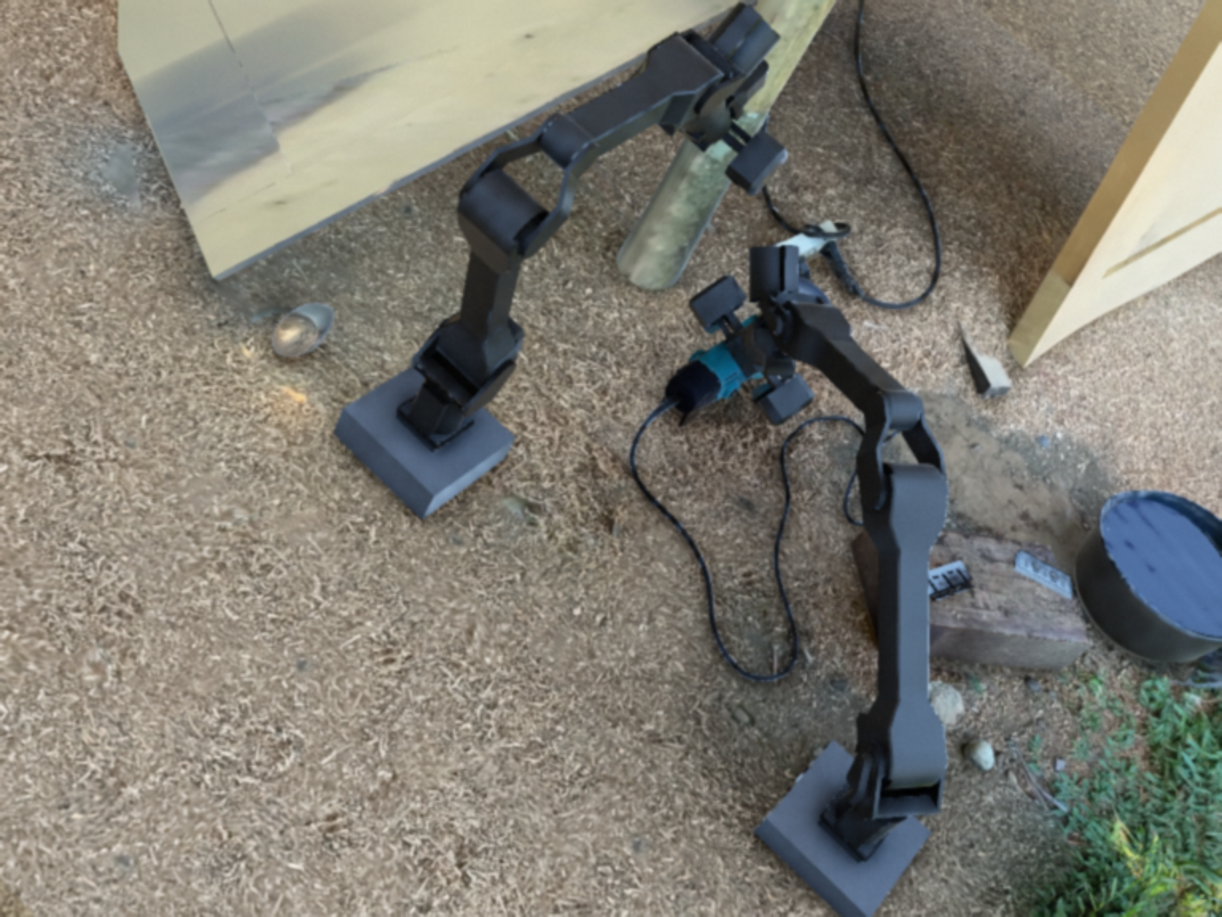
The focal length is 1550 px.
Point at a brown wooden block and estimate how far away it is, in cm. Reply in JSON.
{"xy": [1006, 600], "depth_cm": 184.9}
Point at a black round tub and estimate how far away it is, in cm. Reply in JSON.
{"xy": [1155, 581], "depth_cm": 195.9}
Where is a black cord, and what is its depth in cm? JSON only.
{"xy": [743, 672], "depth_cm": 170.8}
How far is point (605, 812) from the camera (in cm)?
154.7
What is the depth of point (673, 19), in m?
1.76
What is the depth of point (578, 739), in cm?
158.7
